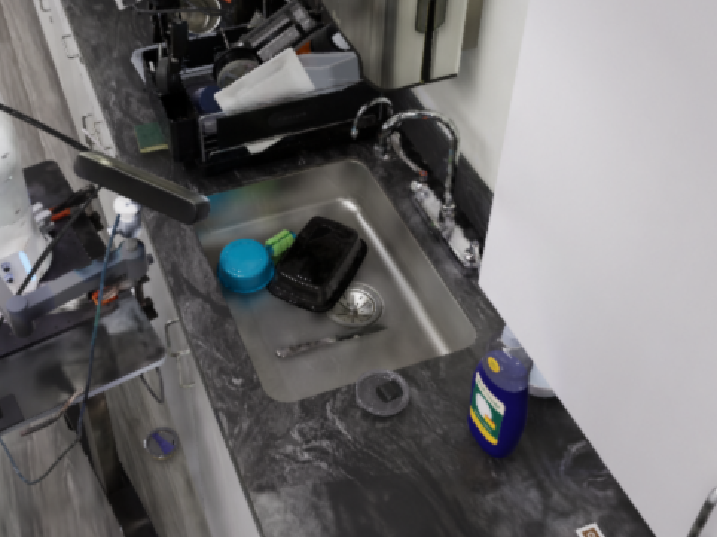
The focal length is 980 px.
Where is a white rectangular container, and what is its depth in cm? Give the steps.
Location: (269, 81)
Edges: (229, 109), (303, 67)
Apparent size = √((303 - 229)² + (109 - 67)²) = 85 px
True size ≈ 17.2 cm
Distance from the camera = focal length · true size / apparent size = 980 · 17.2 / 85 = 198.3 cm
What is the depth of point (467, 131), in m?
1.876
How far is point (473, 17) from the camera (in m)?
1.714
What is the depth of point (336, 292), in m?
1.980
